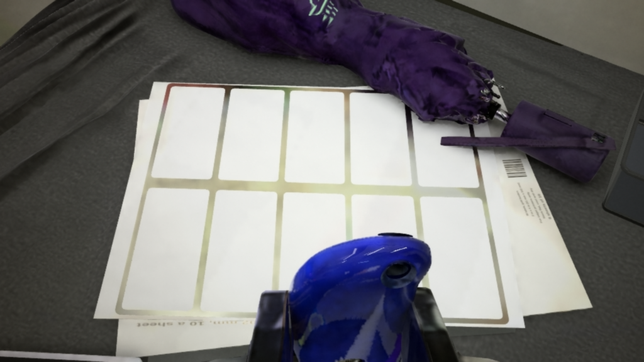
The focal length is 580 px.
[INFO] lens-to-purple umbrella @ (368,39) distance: 48.4 centimeters
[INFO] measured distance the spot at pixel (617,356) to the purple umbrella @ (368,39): 29.7 centimeters
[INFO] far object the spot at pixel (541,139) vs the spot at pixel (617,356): The spot at pixel (541,139)
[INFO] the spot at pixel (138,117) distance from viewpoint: 47.3 centimeters
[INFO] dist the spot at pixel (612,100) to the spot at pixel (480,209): 18.0 centimeters
